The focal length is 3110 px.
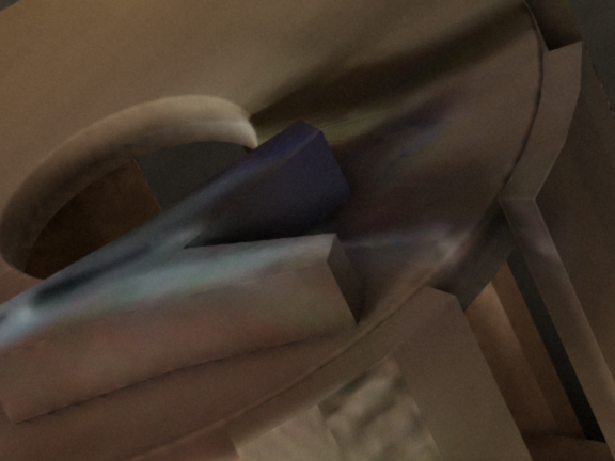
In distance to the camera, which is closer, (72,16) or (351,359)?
(351,359)

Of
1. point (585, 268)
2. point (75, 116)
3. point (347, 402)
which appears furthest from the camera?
point (75, 116)

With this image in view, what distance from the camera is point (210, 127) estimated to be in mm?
647

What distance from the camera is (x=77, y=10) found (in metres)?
0.691

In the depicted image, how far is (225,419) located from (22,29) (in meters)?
0.169

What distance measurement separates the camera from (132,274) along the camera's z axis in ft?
1.871

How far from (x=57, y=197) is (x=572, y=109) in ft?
0.398

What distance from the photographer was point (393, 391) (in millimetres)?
554

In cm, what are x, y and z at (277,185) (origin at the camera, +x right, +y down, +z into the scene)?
(-0.6, -0.8, 58.0)

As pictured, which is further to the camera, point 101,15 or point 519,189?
point 101,15

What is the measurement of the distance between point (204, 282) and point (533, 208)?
0.063 metres

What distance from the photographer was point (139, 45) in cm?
66.8

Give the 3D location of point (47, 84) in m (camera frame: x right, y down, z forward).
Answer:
(-0.056, -0.031, 0.670)

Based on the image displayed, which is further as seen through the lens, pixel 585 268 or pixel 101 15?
pixel 101 15

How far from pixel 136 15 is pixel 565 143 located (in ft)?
0.439

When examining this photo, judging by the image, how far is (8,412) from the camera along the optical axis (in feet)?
1.883

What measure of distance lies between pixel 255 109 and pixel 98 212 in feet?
0.358

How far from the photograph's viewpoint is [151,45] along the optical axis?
0.666 meters

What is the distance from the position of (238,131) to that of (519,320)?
13.1 centimetres

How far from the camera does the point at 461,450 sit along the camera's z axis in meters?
0.567

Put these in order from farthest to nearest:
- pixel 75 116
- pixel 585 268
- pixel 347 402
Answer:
pixel 75 116
pixel 585 268
pixel 347 402

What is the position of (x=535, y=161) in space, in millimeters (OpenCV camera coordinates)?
(42, -13, 579)

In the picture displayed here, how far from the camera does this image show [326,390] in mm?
549
